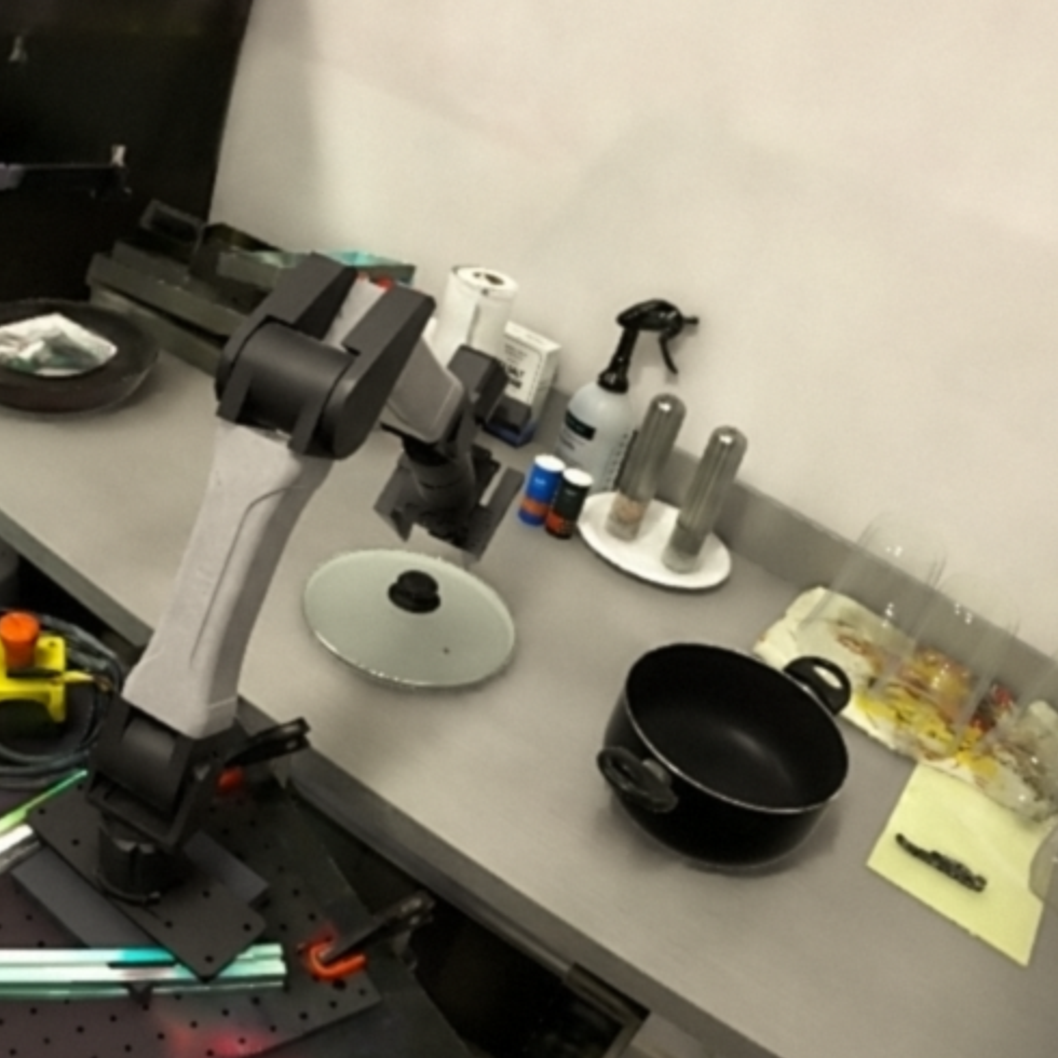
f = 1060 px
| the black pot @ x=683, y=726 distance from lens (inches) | 45.4 |
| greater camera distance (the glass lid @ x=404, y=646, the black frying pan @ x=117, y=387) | black frying pan |
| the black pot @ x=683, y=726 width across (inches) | 10.0 |
